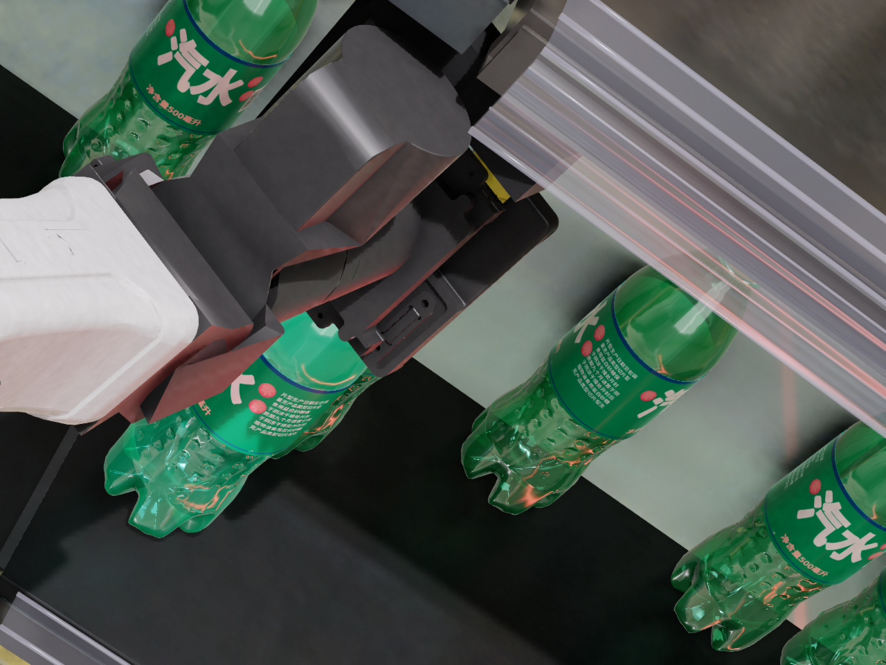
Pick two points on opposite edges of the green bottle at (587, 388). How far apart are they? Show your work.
Real size ≈ 6.0 cm
Opposite edges: (551, 349), (631, 436)
Apparent size = √((631 - 551)² + (436 - 349)²) = 118 px
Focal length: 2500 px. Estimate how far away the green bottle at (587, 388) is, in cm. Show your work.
Depth = focal length · real size / apparent size = 2500 · 6.0 / 118 = 127.1 cm
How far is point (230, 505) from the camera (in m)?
1.223
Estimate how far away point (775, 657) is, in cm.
138.2
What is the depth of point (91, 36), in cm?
127.0
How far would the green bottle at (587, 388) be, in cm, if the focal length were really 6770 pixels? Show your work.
Depth = focal length · real size / apparent size = 6770 · 6.0 / 118 = 344.2 cm
